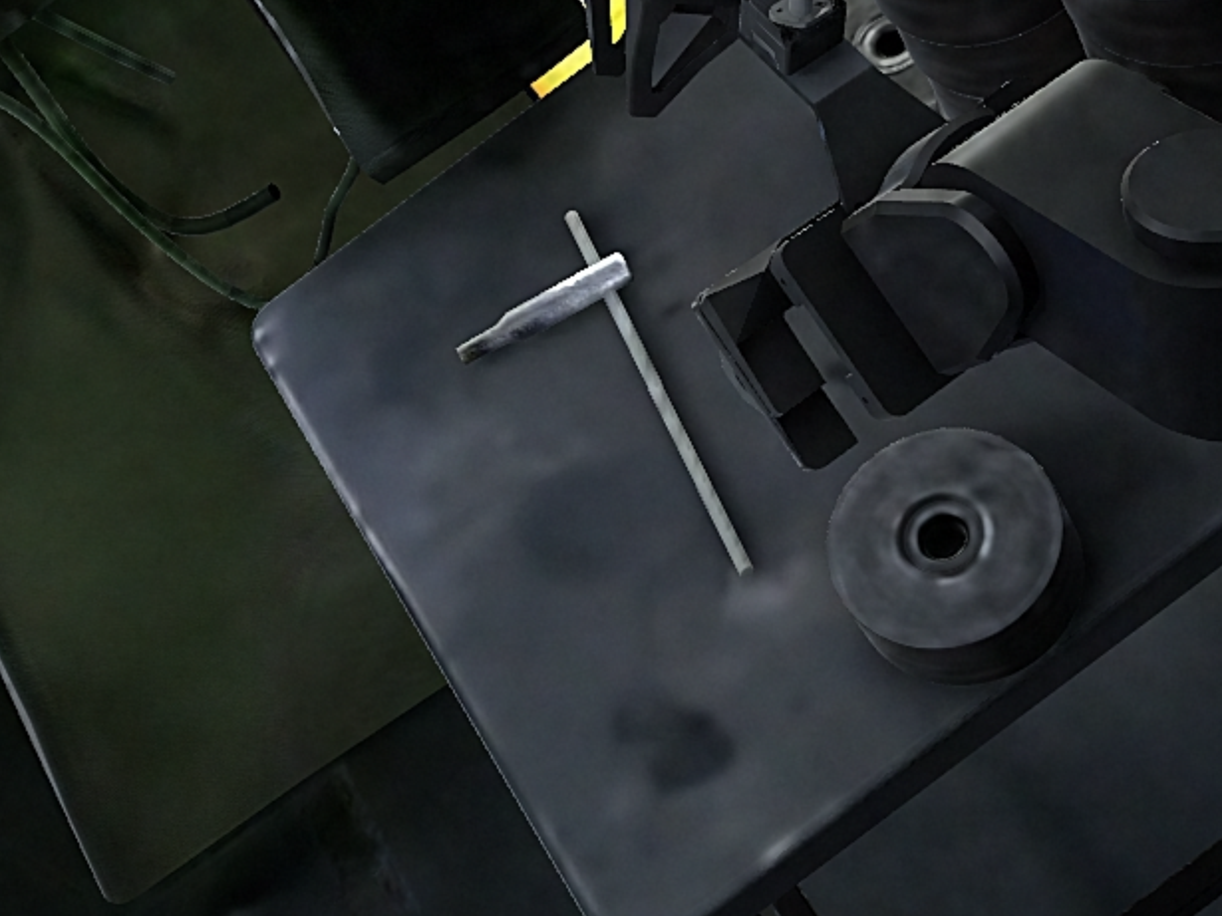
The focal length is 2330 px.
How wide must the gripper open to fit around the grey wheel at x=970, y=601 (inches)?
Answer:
3.8
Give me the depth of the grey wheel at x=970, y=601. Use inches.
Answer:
36.4
